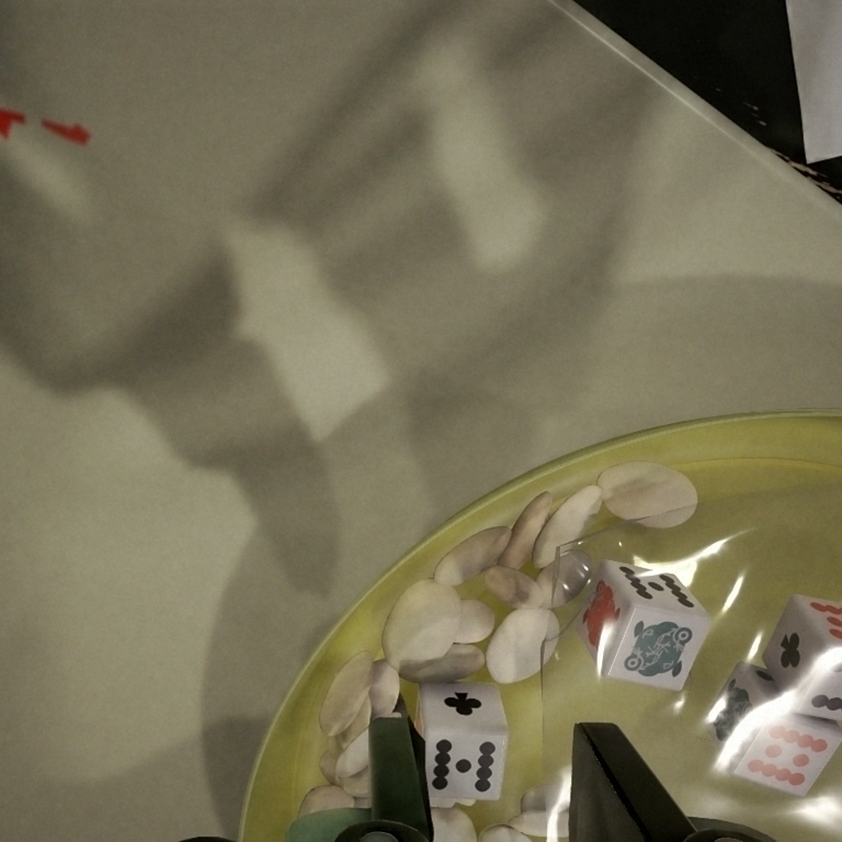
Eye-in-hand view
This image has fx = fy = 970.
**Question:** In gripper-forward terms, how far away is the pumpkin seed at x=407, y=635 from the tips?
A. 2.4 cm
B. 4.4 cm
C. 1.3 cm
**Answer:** A.

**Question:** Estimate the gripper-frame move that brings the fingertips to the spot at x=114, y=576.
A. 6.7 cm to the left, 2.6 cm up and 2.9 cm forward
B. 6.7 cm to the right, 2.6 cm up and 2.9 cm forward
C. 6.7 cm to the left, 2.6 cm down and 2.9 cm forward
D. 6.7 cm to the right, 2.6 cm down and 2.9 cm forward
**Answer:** A.

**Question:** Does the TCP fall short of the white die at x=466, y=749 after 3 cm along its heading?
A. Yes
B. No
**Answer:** B.

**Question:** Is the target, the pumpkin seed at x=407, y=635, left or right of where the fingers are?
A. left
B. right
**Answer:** A.

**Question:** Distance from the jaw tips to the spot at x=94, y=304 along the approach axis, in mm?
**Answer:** 16 mm

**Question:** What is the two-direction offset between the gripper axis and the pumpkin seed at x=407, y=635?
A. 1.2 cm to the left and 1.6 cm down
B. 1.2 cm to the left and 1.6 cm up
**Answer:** B.

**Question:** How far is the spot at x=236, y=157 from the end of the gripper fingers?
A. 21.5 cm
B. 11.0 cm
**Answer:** B.

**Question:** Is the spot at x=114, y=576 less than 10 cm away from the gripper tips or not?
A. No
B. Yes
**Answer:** B.

